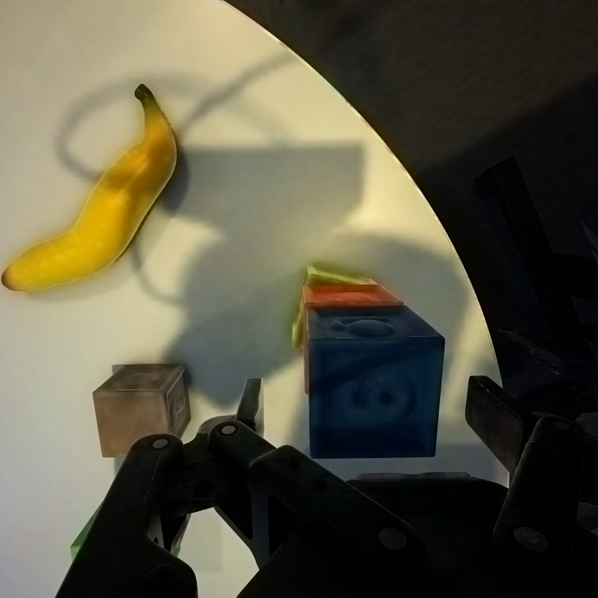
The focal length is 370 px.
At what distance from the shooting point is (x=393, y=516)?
7.1 cm

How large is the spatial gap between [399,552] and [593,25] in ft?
4.336

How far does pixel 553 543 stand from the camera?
0.066m

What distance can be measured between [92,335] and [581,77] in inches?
48.81

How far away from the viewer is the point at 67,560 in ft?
1.184

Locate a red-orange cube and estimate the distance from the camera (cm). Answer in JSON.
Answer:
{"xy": [341, 294], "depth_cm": 22.7}

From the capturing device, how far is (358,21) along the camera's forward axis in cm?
92.1

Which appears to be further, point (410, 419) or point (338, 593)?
point (410, 419)

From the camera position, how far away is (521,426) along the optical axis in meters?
0.119

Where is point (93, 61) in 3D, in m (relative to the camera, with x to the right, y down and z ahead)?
(-0.148, -0.171, 0.270)

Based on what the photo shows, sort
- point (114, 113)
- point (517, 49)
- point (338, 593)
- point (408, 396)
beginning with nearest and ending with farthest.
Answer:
point (338, 593) → point (408, 396) → point (114, 113) → point (517, 49)

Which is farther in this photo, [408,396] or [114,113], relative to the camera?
[114,113]

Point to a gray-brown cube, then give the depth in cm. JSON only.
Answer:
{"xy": [165, 403], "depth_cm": 26.8}

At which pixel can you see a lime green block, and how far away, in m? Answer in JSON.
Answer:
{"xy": [319, 278], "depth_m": 0.249}

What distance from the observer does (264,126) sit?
280 mm

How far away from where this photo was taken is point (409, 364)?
0.152 meters

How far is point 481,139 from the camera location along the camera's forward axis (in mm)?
979

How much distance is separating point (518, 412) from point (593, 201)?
0.263 m

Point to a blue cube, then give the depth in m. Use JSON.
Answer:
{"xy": [351, 350], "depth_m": 0.149}

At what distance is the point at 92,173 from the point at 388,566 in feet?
1.040

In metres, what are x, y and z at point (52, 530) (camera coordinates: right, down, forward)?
(-0.241, 0.227, 0.353)

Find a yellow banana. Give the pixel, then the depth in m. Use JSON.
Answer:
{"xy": [99, 233], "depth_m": 0.258}
